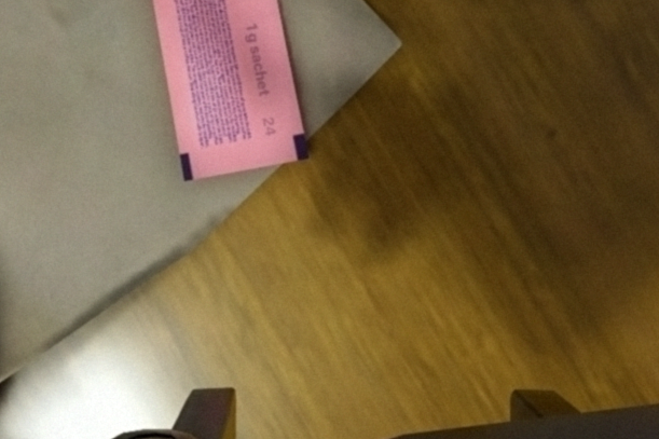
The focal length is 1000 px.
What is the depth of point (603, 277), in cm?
27.7
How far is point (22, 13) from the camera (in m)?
0.276
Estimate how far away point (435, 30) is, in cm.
28.0
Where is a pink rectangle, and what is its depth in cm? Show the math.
Pixel: (235, 49)
Edges: (166, 73), (286, 51)
Apparent span = sqrt((286 - 166)^2 + (73 - 51)^2) = 122 px
True span: about 3.4 cm
Depth = focal length * true span / apparent span = 1000 * 3.4 / 122 = 27.9 cm
